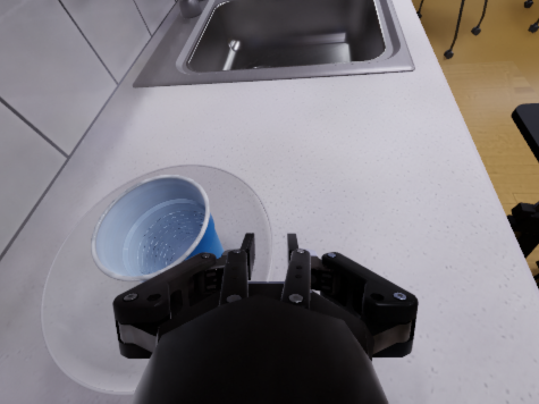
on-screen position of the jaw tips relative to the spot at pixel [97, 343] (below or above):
Above.
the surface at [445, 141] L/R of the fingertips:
Right.
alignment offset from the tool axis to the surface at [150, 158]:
Left by 0.199 m, then up by 0.056 m.
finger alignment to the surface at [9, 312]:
Left by 0.307 m, then down by 0.113 m.
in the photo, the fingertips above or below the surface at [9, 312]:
Above.
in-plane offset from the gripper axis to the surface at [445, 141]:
Right by 0.241 m, then up by 0.083 m.
